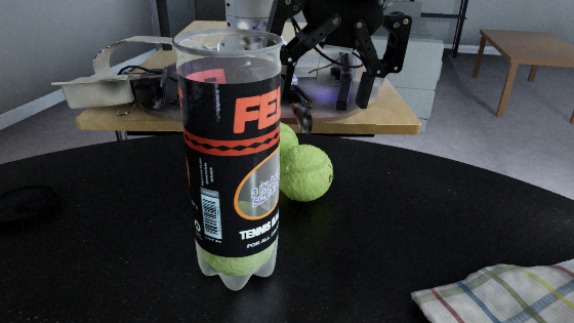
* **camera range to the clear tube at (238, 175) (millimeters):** 302
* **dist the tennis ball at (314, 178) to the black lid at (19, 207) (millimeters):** 334
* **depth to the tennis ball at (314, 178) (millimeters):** 461
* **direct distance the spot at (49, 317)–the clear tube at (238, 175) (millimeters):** 203
